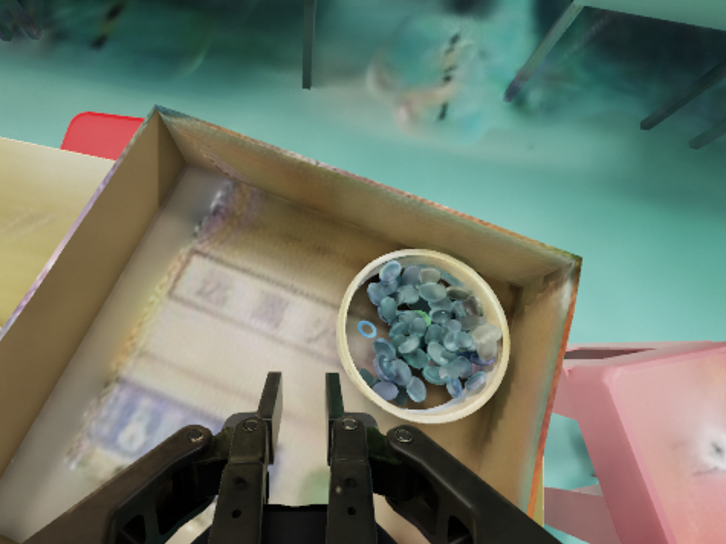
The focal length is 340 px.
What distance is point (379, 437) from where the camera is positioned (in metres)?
0.13

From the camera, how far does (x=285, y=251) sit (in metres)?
0.29

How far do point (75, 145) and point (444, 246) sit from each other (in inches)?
26.54

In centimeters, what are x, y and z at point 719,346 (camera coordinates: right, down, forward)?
(57.4, 12.2, 66.2)

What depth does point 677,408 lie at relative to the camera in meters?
0.60

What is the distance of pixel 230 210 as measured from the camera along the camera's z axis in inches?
11.36

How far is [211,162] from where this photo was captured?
0.28 m

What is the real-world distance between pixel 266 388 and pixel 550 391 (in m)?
0.17

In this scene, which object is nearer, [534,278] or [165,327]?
[165,327]

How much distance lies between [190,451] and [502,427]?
22.0cm

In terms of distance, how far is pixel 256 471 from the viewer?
95mm

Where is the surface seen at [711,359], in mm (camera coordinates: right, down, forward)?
(546, 141, 642)

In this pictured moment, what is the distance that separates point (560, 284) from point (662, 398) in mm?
506

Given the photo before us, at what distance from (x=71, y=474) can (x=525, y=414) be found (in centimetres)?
31.1

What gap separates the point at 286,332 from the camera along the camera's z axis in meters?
0.27

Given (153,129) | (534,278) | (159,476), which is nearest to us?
(159,476)

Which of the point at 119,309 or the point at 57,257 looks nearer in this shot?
the point at 57,257

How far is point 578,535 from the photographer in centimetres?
68.8

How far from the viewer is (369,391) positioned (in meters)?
0.23

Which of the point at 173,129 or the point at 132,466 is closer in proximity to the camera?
the point at 132,466

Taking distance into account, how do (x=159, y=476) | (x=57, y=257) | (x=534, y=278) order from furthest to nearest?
(x=534, y=278) → (x=57, y=257) → (x=159, y=476)

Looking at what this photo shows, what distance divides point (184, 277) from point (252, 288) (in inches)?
2.28

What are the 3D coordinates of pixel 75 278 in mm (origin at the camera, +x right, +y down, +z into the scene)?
(-199, 5, 210)
